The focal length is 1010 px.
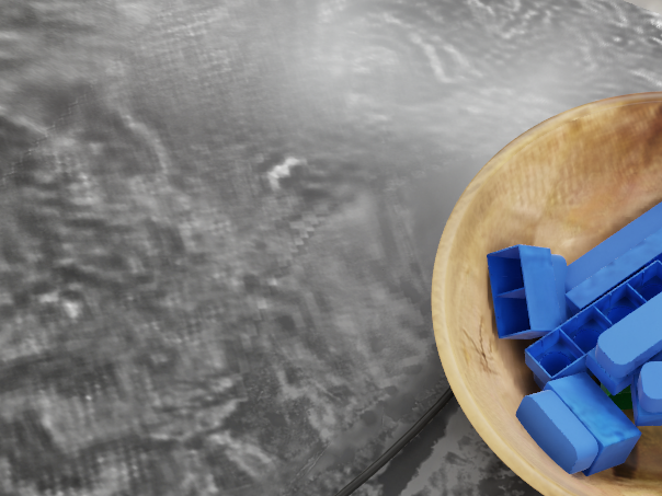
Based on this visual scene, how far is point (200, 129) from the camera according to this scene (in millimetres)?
909

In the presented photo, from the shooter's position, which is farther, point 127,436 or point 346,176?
point 346,176

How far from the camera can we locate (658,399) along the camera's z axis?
633mm

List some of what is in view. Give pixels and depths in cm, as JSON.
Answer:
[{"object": "long blue brick", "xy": [648, 329], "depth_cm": 66.1}]

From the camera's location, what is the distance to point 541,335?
28.68 inches

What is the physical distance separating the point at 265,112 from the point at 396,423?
12.63 inches

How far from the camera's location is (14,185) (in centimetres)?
90.4

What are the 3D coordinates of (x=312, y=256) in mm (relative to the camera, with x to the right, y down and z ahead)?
(-13, 8, 821)

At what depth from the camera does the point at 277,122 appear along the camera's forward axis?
35.49 inches

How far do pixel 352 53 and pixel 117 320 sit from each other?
0.321m

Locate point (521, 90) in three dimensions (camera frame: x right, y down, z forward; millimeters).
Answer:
(168, -139, 883)

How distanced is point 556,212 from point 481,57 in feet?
0.668

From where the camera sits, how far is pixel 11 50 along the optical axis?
99.2 cm

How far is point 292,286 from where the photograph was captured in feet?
2.655

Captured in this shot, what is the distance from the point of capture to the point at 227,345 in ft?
2.589

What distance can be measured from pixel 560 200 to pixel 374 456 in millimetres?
242
